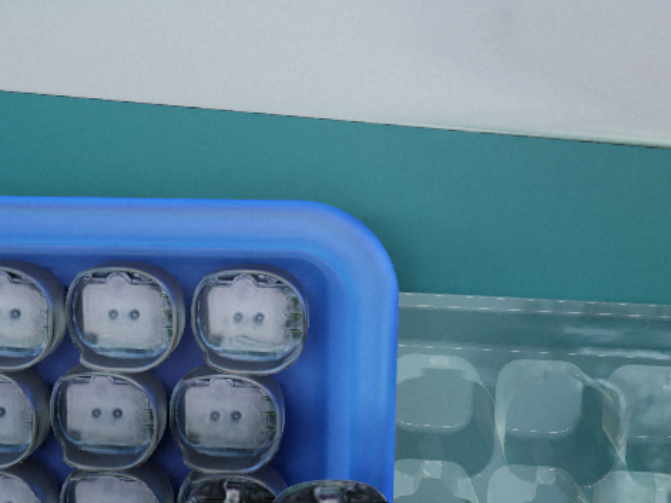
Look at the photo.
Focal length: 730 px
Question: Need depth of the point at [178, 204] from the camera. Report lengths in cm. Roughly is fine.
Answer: 16 centimetres

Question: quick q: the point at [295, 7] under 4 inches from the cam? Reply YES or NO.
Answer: NO

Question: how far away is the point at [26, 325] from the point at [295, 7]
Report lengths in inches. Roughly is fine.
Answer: 4 inches

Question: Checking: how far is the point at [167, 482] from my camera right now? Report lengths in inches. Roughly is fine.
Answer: 7 inches

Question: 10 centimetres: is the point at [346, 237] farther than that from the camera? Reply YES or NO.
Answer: YES

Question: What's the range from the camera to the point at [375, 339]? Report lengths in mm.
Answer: 161 millimetres

